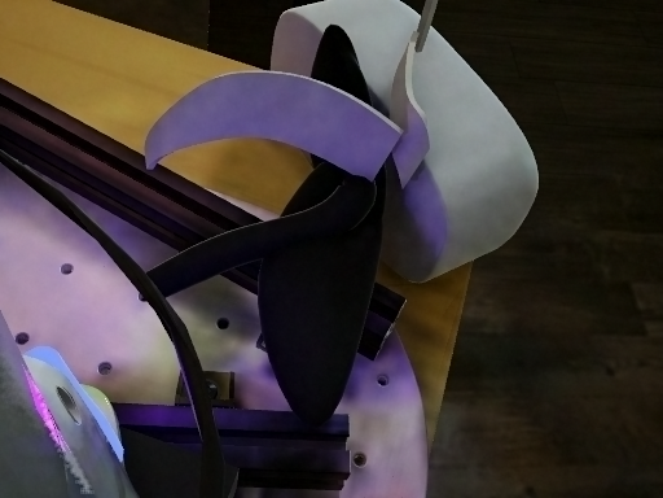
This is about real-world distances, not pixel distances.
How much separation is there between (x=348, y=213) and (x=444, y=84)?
0.282ft

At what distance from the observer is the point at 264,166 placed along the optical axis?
415 millimetres

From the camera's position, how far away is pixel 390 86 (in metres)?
0.340

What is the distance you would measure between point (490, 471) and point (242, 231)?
1270 mm

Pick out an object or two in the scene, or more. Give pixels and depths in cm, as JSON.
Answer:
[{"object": "white headset", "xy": [418, 179], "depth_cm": 32.8}]

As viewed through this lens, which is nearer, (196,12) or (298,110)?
(298,110)

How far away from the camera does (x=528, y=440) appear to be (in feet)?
4.897

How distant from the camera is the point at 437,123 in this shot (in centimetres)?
33.3

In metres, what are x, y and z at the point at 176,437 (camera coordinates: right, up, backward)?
(-0.063, -0.077, -0.293)

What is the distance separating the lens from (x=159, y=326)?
0.338m

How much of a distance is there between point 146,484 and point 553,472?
136.6cm

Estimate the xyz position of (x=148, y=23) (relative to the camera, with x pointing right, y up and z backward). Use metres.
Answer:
(-0.512, 0.628, -2.008)

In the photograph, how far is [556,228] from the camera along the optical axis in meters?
1.821

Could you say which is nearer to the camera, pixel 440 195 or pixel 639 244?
pixel 440 195

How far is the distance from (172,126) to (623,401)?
4.941 ft

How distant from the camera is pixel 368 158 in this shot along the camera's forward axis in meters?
0.308

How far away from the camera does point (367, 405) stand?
0.332 metres
